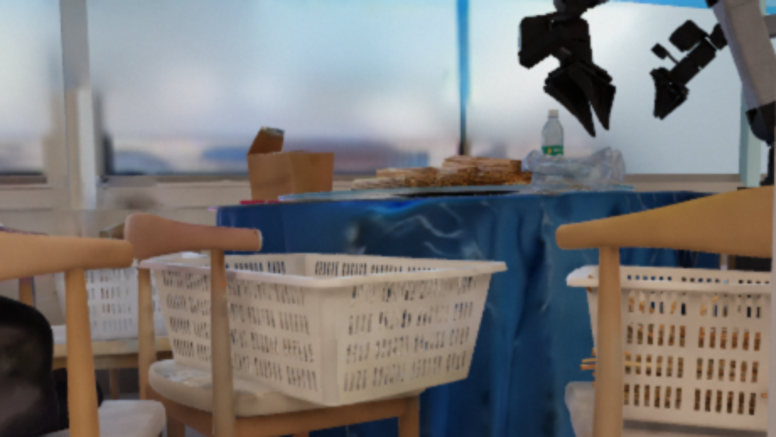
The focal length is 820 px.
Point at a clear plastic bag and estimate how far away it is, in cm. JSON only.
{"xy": [592, 171], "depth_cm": 172.5}
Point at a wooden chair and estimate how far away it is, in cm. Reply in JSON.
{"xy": [194, 395], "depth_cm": 134.6}
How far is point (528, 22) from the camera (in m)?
1.453
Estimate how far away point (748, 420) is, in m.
0.987
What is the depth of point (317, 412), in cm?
136.4
